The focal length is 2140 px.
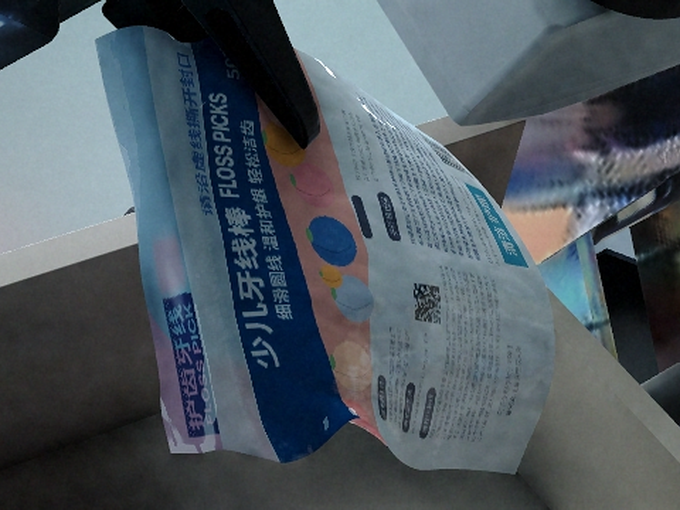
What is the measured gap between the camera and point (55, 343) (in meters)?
0.807

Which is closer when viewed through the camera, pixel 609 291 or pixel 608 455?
pixel 608 455

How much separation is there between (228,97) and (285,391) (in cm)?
9.6

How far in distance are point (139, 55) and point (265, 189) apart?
0.056 meters

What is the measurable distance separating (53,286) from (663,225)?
744mm

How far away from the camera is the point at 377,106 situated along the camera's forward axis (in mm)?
729

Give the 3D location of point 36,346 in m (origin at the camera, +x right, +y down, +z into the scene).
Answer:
(-0.114, 0.034, 0.801)

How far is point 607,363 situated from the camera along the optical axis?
826 mm

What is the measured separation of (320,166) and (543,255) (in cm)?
65.7

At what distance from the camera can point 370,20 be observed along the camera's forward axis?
2.132 m

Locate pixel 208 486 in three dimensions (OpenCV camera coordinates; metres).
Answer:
(-0.052, 0.092, 0.852)

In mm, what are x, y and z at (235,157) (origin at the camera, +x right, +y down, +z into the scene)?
(-32, -30, 654)

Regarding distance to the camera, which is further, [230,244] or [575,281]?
[575,281]

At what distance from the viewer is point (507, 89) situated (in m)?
0.808

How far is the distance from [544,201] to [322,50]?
811 mm

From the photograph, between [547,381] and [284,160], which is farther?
[547,381]

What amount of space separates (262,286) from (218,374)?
39mm

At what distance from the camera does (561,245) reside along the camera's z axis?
1306 millimetres

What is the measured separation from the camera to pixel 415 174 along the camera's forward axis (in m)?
0.714

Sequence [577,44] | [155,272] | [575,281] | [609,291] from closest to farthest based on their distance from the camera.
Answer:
[155,272] < [577,44] < [575,281] < [609,291]

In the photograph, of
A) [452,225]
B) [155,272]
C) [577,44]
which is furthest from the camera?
[577,44]

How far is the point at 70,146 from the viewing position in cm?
191.7

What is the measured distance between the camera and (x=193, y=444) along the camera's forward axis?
0.598m
